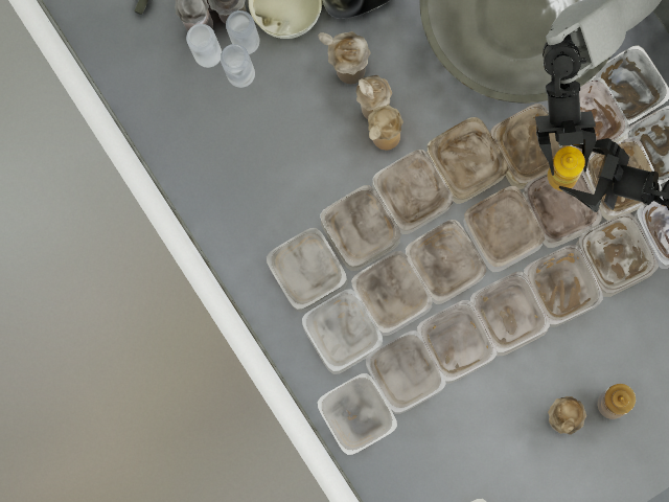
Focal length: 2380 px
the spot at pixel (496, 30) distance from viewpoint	15.2 feet
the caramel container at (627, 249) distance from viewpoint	14.7 feet
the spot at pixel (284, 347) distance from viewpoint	15.1 feet
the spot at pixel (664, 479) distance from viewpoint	14.9 feet
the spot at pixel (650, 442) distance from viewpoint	14.9 feet
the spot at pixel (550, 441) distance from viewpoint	14.9 feet
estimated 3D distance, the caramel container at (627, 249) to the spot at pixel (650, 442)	1.2 feet
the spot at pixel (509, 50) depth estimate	15.2 feet
